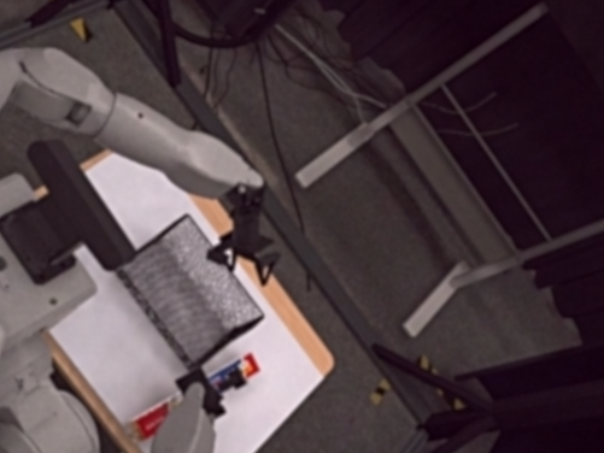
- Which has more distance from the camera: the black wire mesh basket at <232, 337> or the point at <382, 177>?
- The point at <382, 177>.
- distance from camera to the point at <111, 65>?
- 2.70 m.
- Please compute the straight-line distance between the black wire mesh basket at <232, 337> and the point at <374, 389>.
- 1.26 m.
